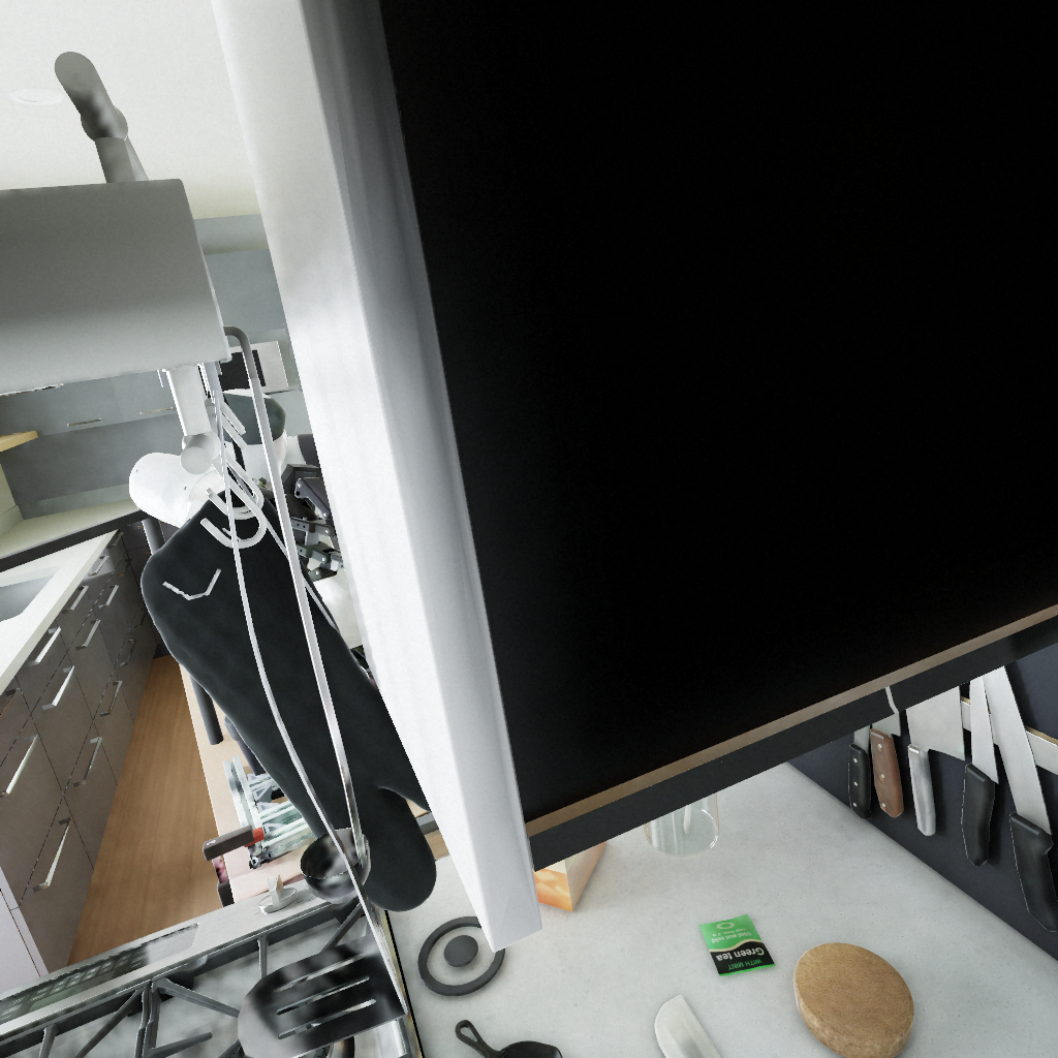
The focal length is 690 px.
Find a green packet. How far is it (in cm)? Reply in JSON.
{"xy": [728, 951], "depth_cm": 82.7}
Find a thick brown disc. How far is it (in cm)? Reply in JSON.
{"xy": [851, 998], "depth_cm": 72.7}
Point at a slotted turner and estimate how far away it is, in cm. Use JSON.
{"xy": [265, 1034], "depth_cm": 37.7}
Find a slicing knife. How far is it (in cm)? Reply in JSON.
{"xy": [1038, 830], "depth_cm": 72.9}
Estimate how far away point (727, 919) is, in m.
0.876
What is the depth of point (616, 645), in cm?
29.4
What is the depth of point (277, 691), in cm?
53.7
